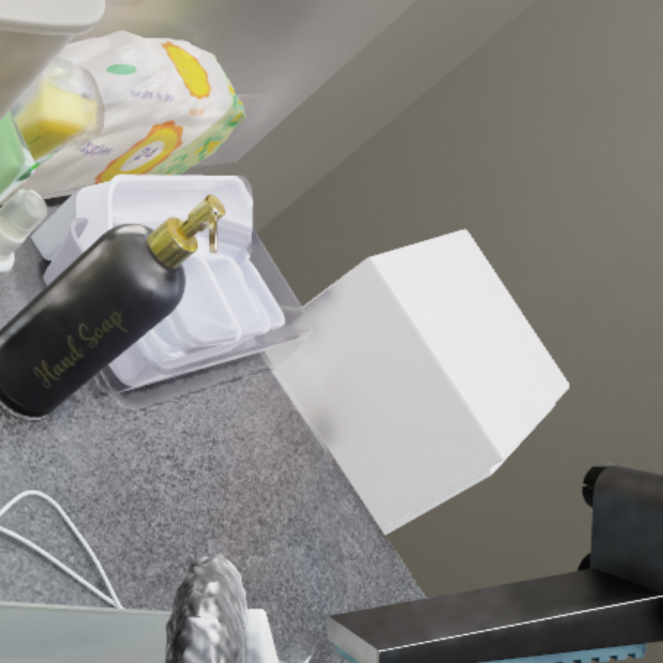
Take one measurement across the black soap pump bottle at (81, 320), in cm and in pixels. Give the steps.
Actual span ≈ 6.8 cm
Endpoints: (49, 284), (115, 359)
Span in pixels = √((115 - 49)² + (359 - 284)²) = 100 px
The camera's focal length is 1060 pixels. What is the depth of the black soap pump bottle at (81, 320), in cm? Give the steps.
Depth = focal length · actual span / span in pixels = 1060 · 6.8 / 100 = 72.1 cm
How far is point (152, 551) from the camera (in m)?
0.810
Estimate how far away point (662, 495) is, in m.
0.213
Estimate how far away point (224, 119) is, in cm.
101.9
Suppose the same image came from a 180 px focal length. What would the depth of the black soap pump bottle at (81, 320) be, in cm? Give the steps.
Depth = focal length · actual span / span in pixels = 180 · 6.8 / 100 = 12.2 cm
